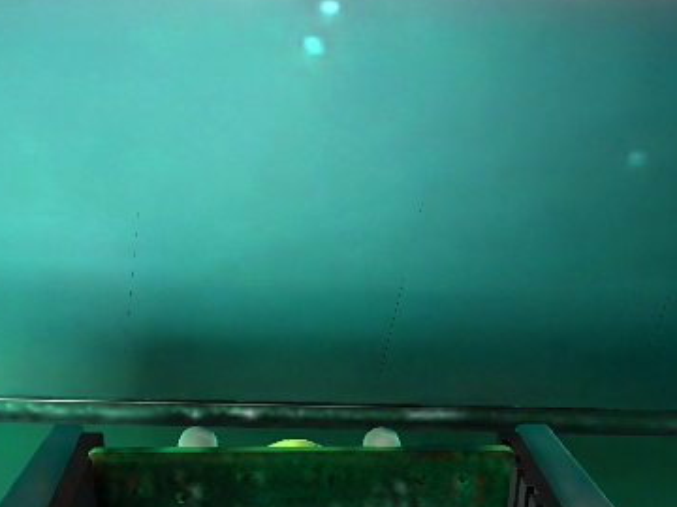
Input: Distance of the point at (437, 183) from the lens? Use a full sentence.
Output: From the lens, the point at (437, 183) is about 15.7 cm away.
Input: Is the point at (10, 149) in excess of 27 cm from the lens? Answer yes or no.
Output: No
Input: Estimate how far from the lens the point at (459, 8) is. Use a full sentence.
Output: From the lens, the point at (459, 8) is about 14.6 cm away.
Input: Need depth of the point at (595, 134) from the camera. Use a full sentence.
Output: Seen from the camera, the point at (595, 134) lies at a depth of 15.5 cm.
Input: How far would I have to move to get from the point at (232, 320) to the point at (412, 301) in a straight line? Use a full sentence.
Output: As the crow flies, the point at (232, 320) to the point at (412, 301) is 3.4 cm.
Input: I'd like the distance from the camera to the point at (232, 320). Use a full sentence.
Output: In this image, the depth of the point at (232, 320) is roughly 16.4 cm.
